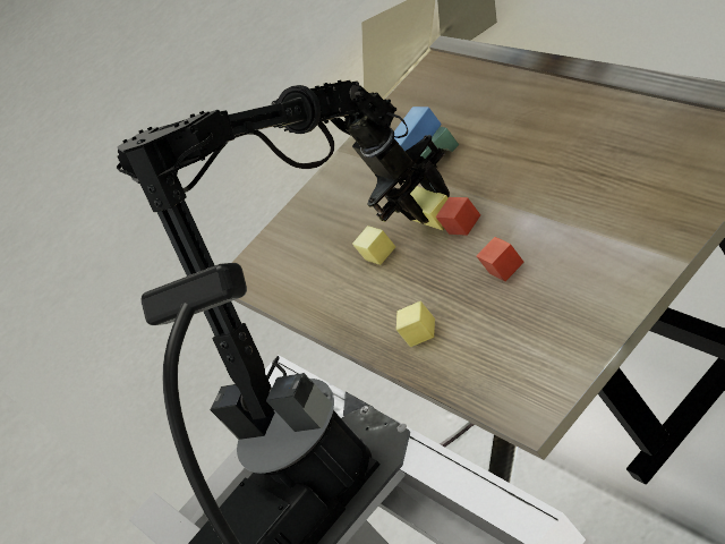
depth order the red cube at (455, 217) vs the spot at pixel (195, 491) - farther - The red cube at (455, 217)
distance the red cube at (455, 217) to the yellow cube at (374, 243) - 0.3 ft
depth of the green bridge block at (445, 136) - 6.2 ft
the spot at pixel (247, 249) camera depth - 6.6 ft
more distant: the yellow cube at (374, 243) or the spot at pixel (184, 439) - The yellow cube at (374, 243)
